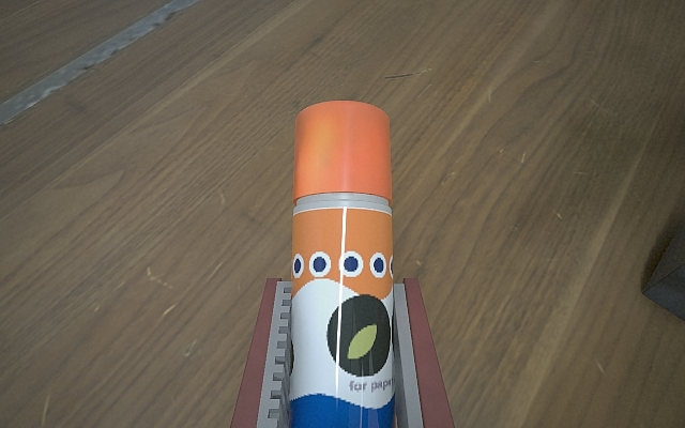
<question>Give the distance from the end effector fingertips to the orange cap. Answer in inches. Answer in JSON.</question>
<answer>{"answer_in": 1.7}</answer>
